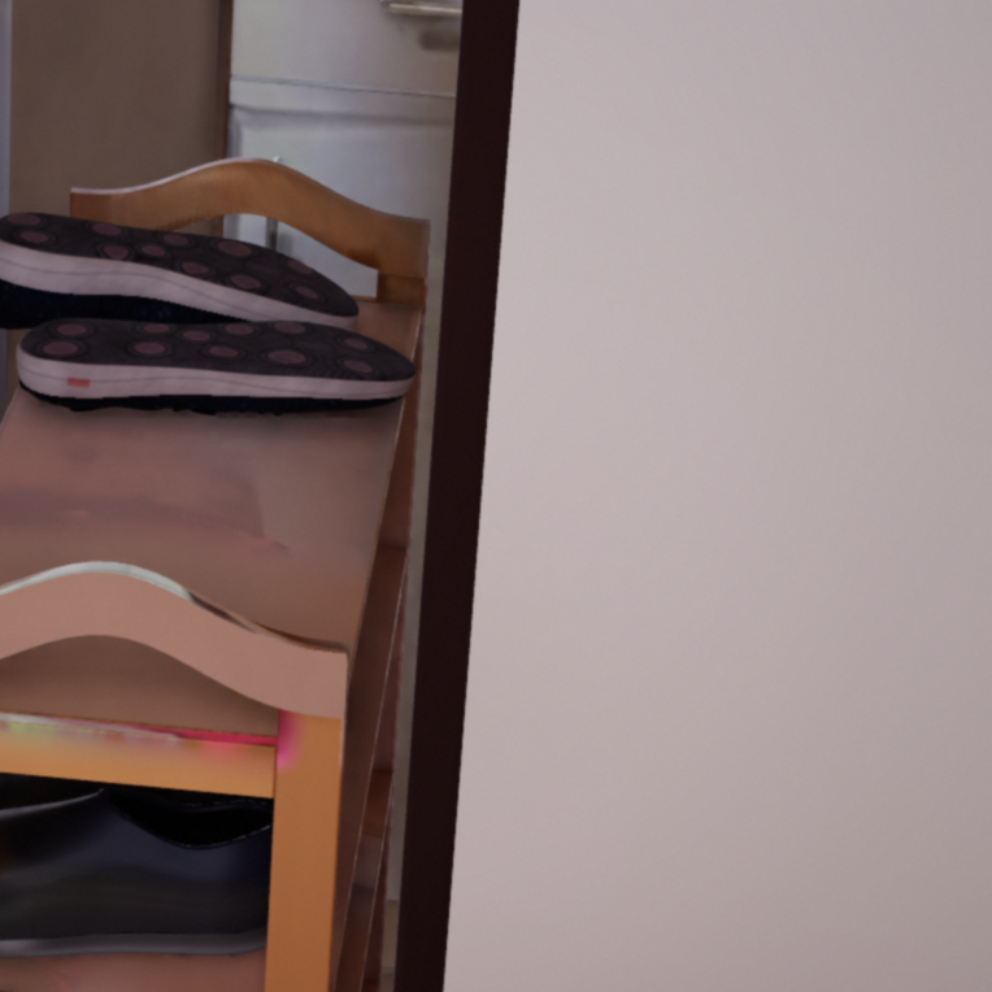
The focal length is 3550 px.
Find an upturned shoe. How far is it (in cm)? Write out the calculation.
Position in the image: (307, 360)
Endpoints: (17, 365), (415, 370)
Apparent size = √((415 - 17)² + (370 - 365)²) = 398 px
True size ≈ 25.7 cm
Depth = focal length × true size / apparent size = 3550 × 25.7 / 398 = 229.2 cm
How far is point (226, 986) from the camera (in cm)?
199.6
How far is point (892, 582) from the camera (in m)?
1.531
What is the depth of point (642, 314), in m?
1.494
